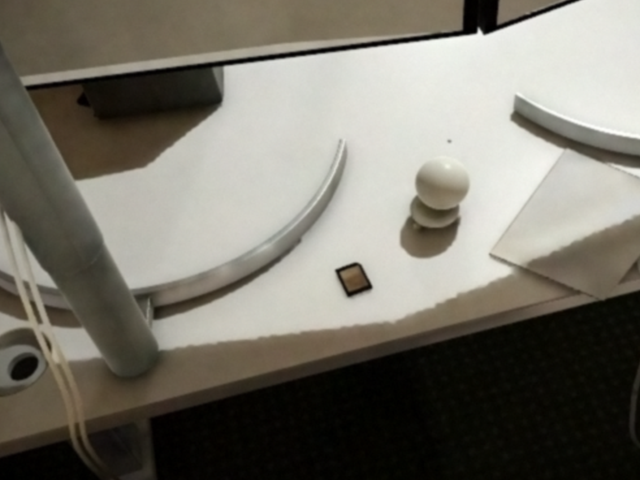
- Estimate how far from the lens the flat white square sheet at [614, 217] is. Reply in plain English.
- About 26.4 in.
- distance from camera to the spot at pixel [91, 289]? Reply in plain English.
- Roughly 21.3 in from the viewpoint.
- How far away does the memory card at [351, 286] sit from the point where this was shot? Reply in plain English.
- I'd say 26.1 in.
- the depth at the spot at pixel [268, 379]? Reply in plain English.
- Somewhere near 24.6 in.
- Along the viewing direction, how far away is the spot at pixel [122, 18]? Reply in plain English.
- The depth is 19.6 in.
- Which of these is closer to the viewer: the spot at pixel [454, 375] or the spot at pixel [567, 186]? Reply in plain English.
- The spot at pixel [567, 186] is closer to the camera.
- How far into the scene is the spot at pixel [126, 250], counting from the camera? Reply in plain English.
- It's about 28.5 in away.
